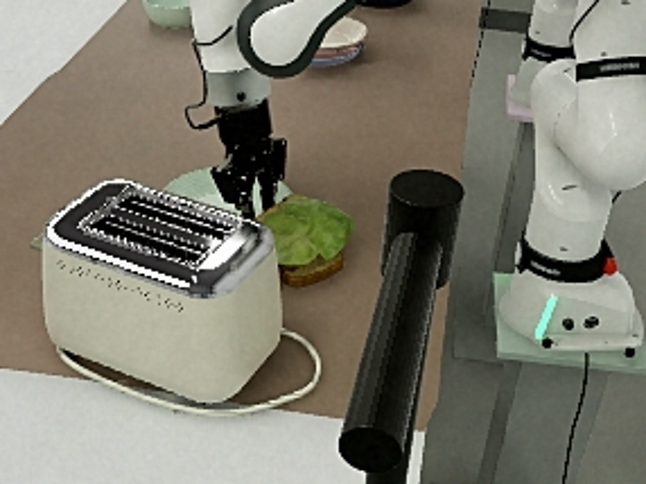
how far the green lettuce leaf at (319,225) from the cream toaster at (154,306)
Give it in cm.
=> Roughly 36.4 centimeters
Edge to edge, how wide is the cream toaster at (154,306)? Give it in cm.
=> Roughly 29.9 centimeters
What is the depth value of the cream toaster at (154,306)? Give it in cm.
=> Roughly 104.3 centimeters
